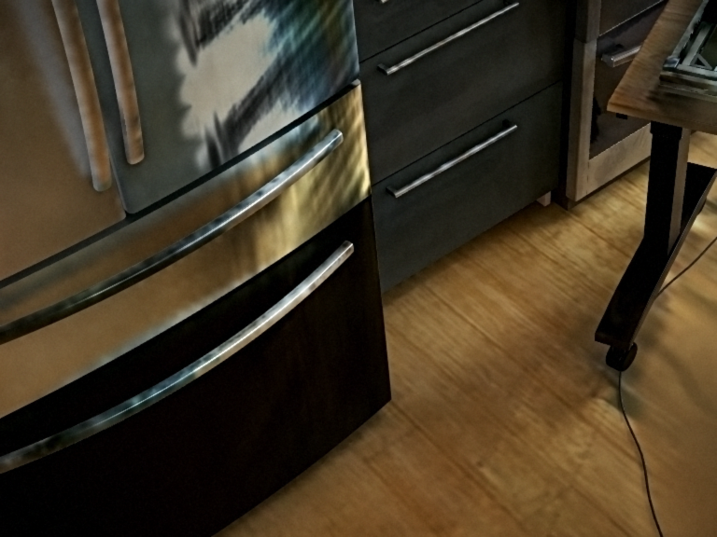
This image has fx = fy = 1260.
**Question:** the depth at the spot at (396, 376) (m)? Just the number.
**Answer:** 2.70

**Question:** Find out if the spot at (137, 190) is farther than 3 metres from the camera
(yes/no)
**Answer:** No.

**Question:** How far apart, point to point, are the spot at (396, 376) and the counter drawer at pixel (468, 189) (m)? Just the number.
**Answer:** 0.44

